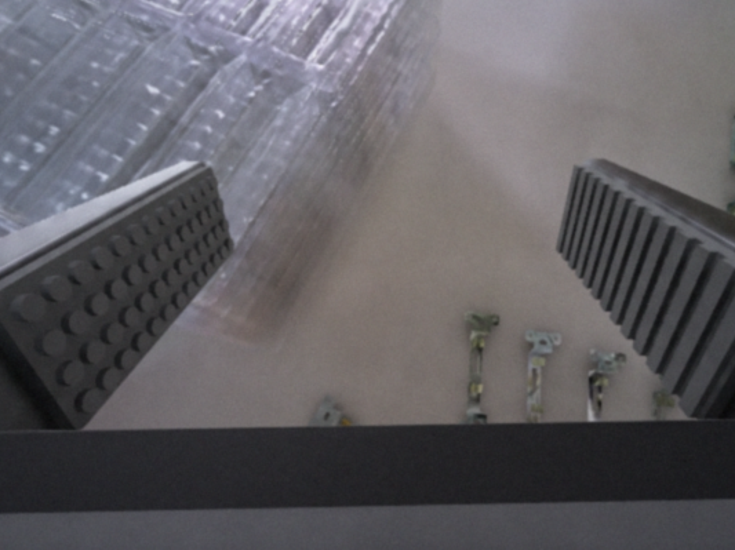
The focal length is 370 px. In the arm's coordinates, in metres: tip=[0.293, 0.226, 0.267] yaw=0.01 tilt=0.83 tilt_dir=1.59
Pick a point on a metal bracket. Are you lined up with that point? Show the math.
Metal bracket: pixel (534, 403)
Going straight down, the gripper lands at: (404, 332)
Gap right in the picture ≈ 0.115 m
Gap up in the picture ≈ -0.064 m
Picture right, in the arm's axes = (cos(yaw), sin(yaw)) = (cos(0.01), sin(0.01)) = (1.000, 0.010)
Picture up, in the arm's axes = (-sin(yaw), cos(yaw)) = (-0.010, 1.000)
Move = gap right × picture right + gap up × picture up = 0.115 × (1.000, 0.010) + (-0.064) × (-0.010, 1.000) = (0.116, -0.063) m
Goal = tip + move = (0.293, 0.226) + (0.116, -0.063) = (0.409, 0.163) m
Length of the move = √(0.116² + (-0.063)²) = 0.132 m
Lined up (within 0.02 m)? 0.132 ≥ 0.02, so no
